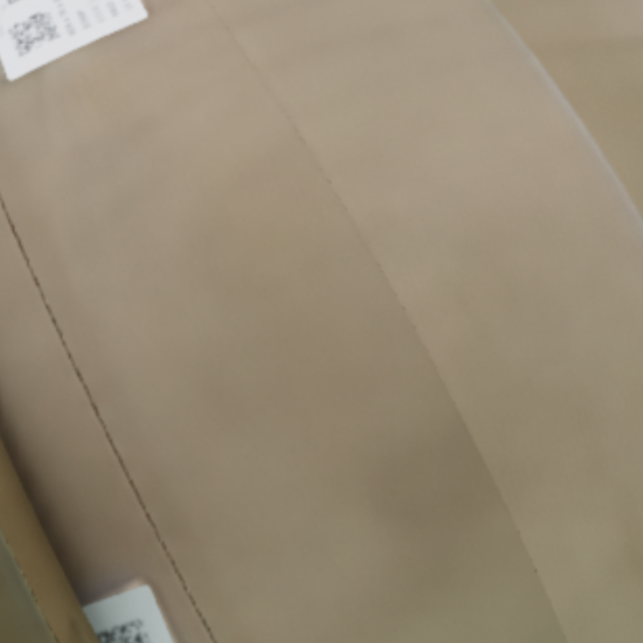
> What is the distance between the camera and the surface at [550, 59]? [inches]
roughly 6.4in
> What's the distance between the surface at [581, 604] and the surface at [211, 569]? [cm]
roughly 8.5cm
